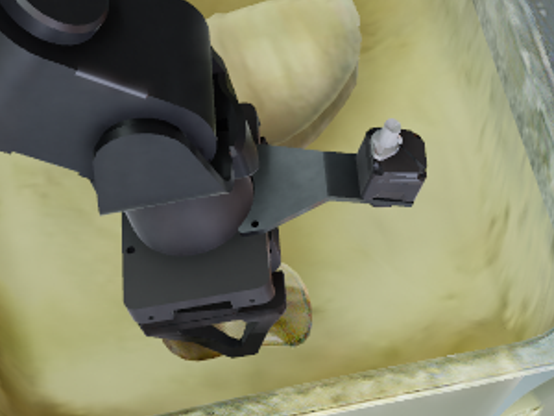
Need the closer of pixel column 104, row 206 and pixel column 196, row 400 to the camera. pixel column 104, row 206
What's nearer the camera in this picture, pixel column 373, row 363 or pixel column 216, row 222? pixel column 216, row 222
Could you estimate how far pixel column 534, row 47 is from the camera? 737 mm
How far does the camera sit from pixel column 366, row 34? 860 mm
Please tell me the depth of pixel column 259, row 185 as seen from the camera. 659 mm
Kindly provide the distance between pixel column 366, row 34 and pixel column 373, row 363. 204 mm
